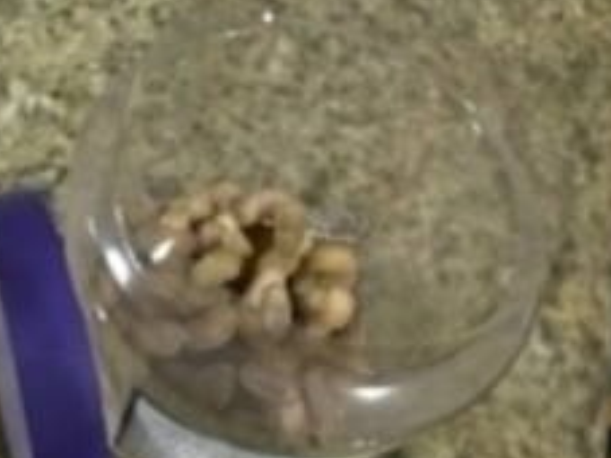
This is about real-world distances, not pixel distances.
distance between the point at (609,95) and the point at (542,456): 22cm
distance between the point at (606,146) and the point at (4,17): 33cm
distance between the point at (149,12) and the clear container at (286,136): 17cm
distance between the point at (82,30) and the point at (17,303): 24cm
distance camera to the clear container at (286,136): 29cm
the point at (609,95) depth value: 48cm
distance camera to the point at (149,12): 41cm
